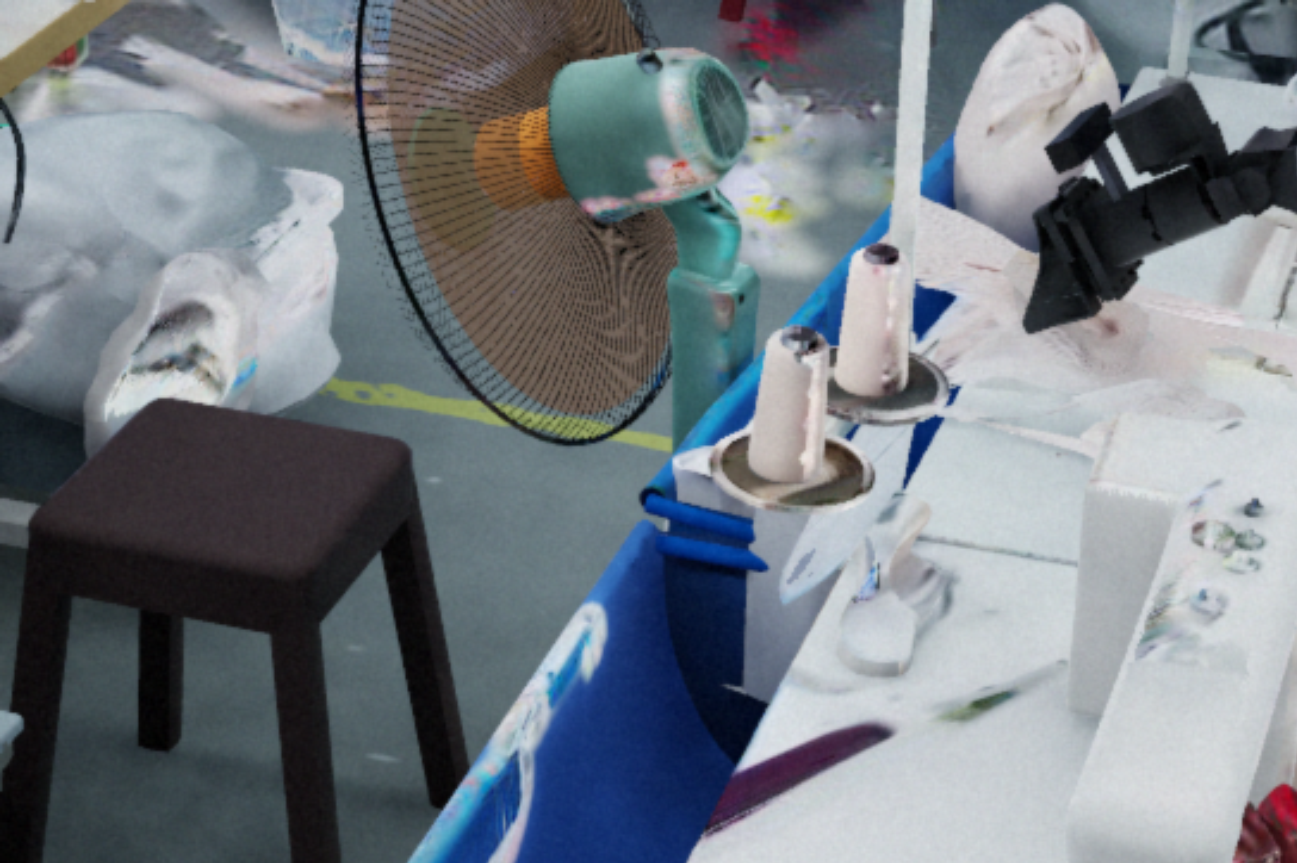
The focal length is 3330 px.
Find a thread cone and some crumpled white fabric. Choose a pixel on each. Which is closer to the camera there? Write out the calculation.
Thread cone: at (792, 373), depth ≈ 221.7 cm
Crumpled white fabric: at (902, 578), depth ≈ 254.3 cm
Depths: 221.7 < 254.3
Closer: thread cone
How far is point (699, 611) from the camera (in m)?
2.713
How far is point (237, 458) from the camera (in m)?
3.360
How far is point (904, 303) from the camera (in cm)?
234.8
